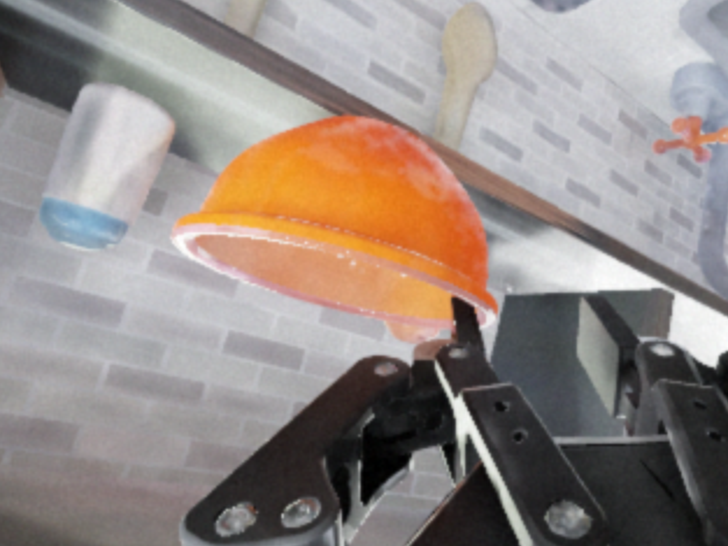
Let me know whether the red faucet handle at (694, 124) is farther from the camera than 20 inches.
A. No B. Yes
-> A
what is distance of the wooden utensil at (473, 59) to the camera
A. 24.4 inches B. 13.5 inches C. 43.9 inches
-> B
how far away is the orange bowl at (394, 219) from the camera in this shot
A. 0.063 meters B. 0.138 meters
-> B
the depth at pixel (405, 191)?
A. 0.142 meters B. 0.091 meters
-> A
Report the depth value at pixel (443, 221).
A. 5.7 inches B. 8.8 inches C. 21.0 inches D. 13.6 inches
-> A
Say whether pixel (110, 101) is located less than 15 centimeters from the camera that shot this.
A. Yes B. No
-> B
